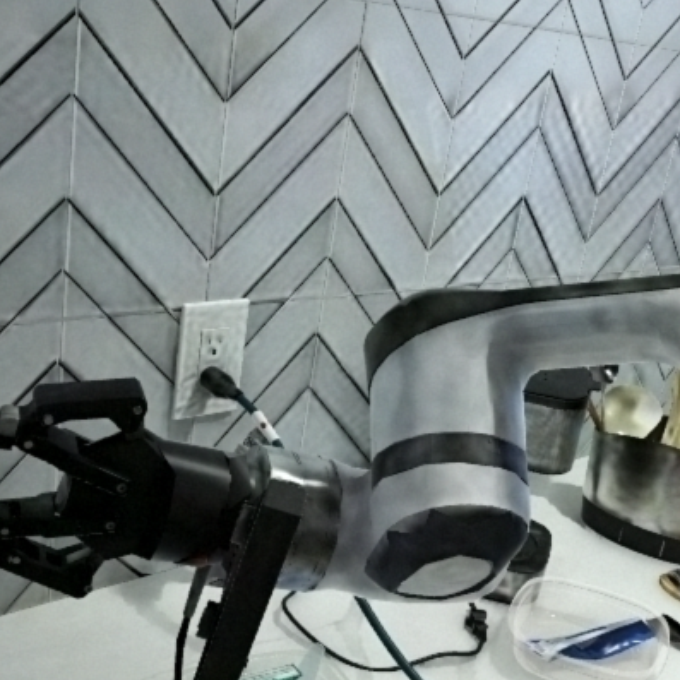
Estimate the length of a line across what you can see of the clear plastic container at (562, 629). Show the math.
True span ~ 17.1 cm
Edge pixels: (507, 611), (666, 664)
Span in the image = sqrt((666 - 507)**2 + (664 - 611)**2) = 168 px
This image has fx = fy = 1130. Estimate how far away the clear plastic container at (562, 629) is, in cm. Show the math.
Depth = focal length * true span / span in the image = 1130 * 17.1 / 168 = 115.0 cm
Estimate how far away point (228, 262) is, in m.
1.098
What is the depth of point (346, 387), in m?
1.289
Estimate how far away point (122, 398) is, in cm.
62.4
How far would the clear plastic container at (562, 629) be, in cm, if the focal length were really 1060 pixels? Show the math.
Depth = focal length * true span / span in the image = 1060 * 17.1 / 168 = 107.9 cm
